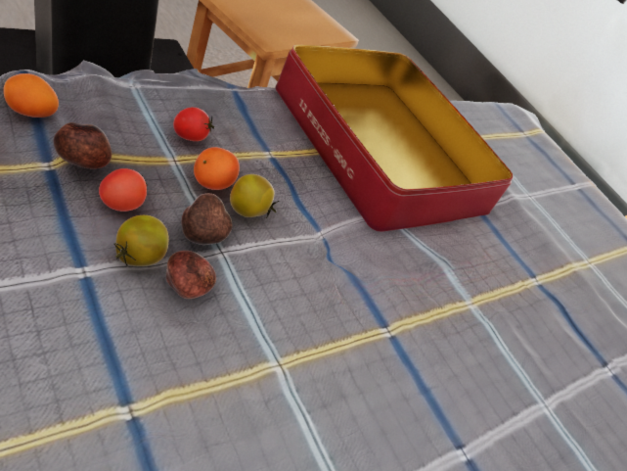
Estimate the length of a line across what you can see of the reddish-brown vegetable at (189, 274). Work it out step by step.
Physical size ~ 3.6 cm
Opposite edges: (171, 256), (207, 292)
Size in the image = sqrt((207 - 171)**2 + (292 - 256)**2) = 51 px
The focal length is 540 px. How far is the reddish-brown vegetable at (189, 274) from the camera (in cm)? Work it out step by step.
Distance = focal length * physical size / size in the image = 540 * 3.6 / 51 = 38.1 cm
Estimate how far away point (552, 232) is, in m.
0.636
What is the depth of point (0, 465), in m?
0.289
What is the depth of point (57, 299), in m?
0.363
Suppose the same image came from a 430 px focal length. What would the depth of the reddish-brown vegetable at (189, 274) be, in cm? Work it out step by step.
Distance = focal length * physical size / size in the image = 430 * 3.6 / 51 = 30.4 cm
